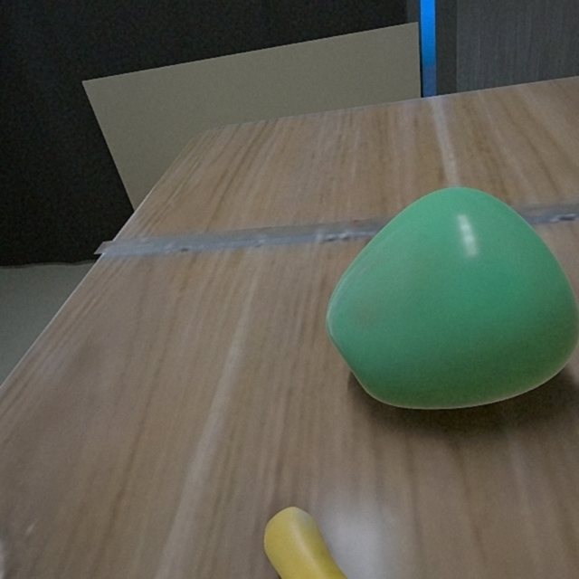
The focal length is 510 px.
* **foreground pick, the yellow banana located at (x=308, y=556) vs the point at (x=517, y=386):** the yellow banana located at (x=308, y=556)
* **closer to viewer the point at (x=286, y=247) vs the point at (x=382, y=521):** the point at (x=382, y=521)
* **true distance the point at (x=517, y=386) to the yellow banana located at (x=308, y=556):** 8 centimeters
